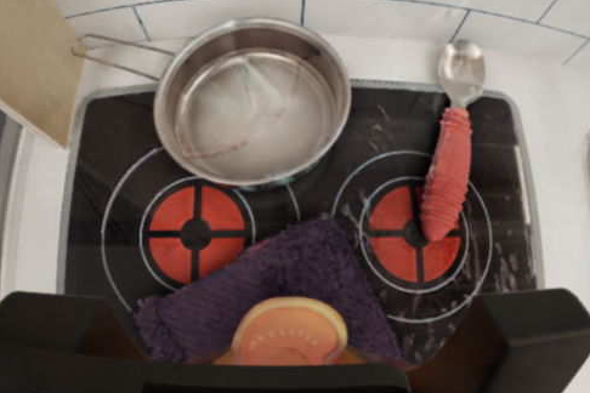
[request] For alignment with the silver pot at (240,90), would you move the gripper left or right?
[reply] left
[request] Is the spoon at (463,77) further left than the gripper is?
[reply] no
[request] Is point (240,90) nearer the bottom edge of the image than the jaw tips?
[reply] no
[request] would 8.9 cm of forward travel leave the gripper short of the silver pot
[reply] yes
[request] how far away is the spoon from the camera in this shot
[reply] 21.0 cm
